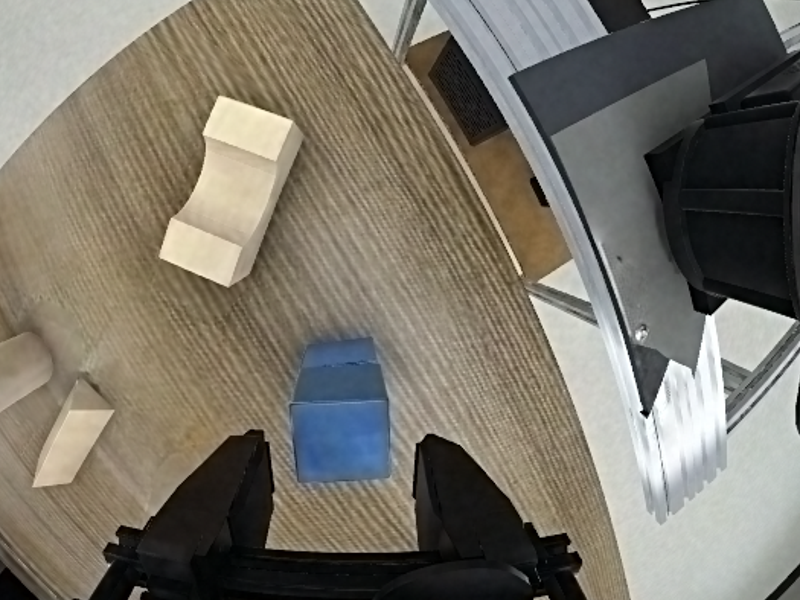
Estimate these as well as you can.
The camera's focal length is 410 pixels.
In the gripper's frame, where vertically is the blue wooden cube compared with the gripper's line of pointing? -> up 1.8 cm
You're trying to reach the wooden triangular prism. Move left or right? -> left
Verify: TCP axis passes within 0.74 cm of the blue block located at 349,395. (yes/no) -> no
Along the approach vector, what's the offset from the TCP to the blue wooden cube? -> 4.3 cm
How far should the fingers shift up or down, in the wrist frame, to be in line with the wooden arch block located at 264,157? -> up 8.9 cm
